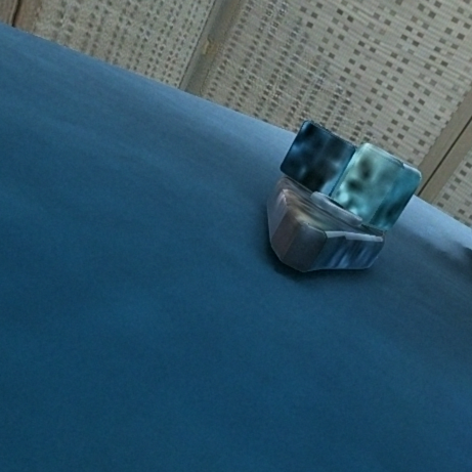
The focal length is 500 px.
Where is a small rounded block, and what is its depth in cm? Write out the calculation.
Pixel: (323, 169)
Endpoints: (302, 185), (332, 132)
Size in the image = sqrt((332 - 302)^2 + (185 - 132)^2) = 61 px
Actual size: about 1.8 cm
Distance from the camera = focal length * actual size / size in the image = 500 * 1.8 / 61 = 14.8 cm
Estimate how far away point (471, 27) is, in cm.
85.0
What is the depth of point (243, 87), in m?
0.971
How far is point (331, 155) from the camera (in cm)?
14.9
